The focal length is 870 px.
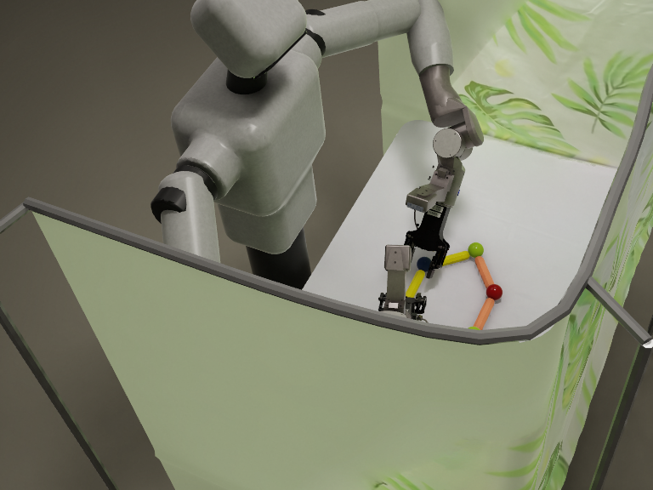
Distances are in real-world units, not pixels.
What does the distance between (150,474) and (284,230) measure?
1.049 m

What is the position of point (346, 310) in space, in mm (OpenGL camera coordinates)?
(22, -71, -945)

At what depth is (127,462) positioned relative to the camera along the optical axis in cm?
245.5

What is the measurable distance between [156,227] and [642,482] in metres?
1.730

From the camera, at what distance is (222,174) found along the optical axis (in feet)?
4.815

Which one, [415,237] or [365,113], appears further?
[365,113]

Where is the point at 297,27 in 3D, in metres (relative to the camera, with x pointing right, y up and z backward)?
(-0.047, 0.350, -1.410)

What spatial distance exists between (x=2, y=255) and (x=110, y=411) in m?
0.783

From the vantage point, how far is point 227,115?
4.894 feet

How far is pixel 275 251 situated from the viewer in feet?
5.753

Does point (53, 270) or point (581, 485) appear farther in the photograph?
point (53, 270)

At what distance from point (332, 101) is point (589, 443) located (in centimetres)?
161.9

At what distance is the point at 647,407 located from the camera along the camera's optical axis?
95.44 inches

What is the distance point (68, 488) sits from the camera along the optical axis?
2419 mm

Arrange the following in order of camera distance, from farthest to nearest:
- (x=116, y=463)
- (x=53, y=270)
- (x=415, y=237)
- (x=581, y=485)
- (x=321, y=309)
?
(x=53, y=270), (x=116, y=463), (x=581, y=485), (x=415, y=237), (x=321, y=309)

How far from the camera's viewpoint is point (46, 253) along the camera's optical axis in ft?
9.781

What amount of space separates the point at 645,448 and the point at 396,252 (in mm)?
1185

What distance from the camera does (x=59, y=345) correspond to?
8.961ft

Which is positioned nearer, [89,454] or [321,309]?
[321,309]

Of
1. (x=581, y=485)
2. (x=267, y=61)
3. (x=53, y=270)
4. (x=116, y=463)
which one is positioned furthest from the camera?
(x=53, y=270)

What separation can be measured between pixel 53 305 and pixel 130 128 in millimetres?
836

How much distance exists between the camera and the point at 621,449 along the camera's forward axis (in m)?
2.353

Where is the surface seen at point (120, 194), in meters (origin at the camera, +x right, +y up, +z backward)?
(-0.738, 0.181, -3.133)
